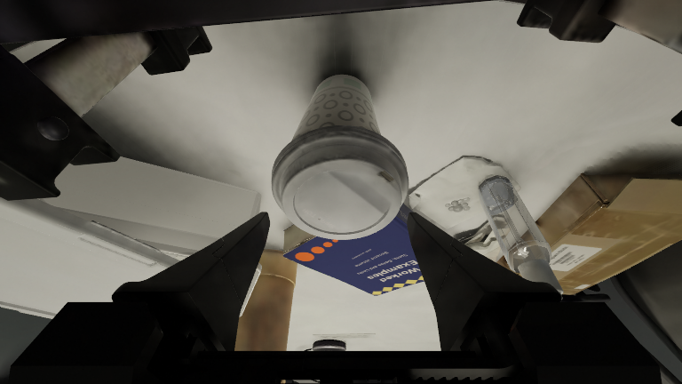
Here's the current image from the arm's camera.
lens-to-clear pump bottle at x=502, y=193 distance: 11.7 in.
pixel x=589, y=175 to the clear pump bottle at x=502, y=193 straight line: 5.0 in.
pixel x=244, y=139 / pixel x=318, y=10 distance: 9.1 in.
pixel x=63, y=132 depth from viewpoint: 2.9 in.
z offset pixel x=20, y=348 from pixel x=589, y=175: 35.1 in.
